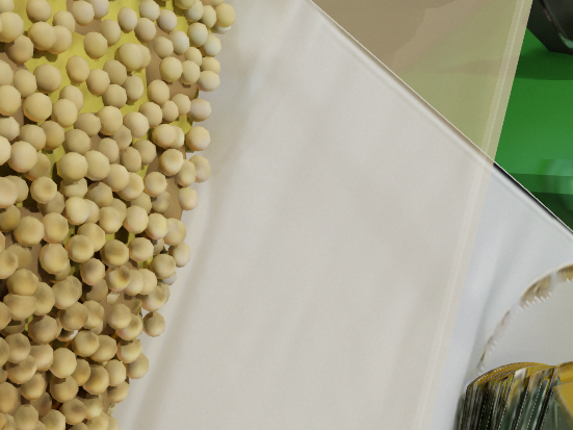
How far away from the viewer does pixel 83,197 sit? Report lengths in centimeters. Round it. 36 centimetres
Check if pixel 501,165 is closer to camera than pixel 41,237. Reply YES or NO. NO
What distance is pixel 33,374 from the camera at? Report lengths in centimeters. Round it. 34 centimetres
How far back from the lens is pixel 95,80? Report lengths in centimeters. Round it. 37 centimetres
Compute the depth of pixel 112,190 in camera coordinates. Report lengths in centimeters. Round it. 37 centimetres
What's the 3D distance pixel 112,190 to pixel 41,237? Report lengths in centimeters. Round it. 4 centimetres
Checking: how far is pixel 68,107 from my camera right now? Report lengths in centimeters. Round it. 35 centimetres
